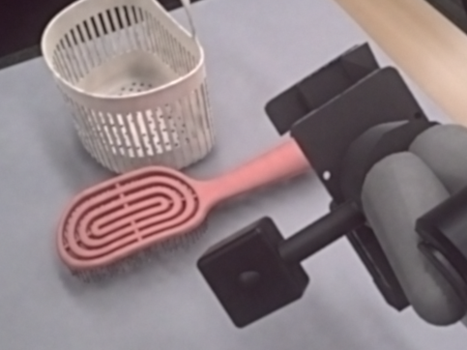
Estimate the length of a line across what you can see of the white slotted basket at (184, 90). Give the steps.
Real span: about 12.2 cm
Edges: (66, 107), (200, 46)
Span in pixels = sqrt((200 - 66)^2 + (107 - 46)^2) = 147 px
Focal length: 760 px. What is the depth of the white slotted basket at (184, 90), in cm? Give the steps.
Distance from the camera = focal length * real span / span in pixels = 760 * 12.2 / 147 = 63.1 cm
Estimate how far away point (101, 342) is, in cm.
54.7
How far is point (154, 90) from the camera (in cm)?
58.3
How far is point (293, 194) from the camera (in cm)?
63.0
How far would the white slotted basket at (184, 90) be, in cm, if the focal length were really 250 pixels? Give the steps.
Distance from the camera = focal length * real span / span in pixels = 250 * 12.2 / 147 = 20.7 cm
